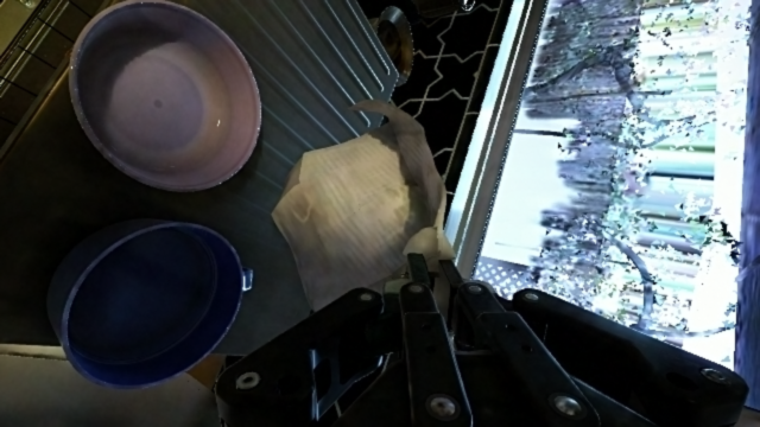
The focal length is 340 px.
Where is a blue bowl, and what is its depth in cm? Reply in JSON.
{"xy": [179, 306], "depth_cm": 25.7}
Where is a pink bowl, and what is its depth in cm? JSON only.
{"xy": [143, 99], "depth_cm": 23.3}
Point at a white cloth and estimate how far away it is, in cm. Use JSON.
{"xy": [372, 171], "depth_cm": 27.6}
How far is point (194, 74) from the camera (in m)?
0.258
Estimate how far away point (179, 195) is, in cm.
26.8
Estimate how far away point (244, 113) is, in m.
0.271
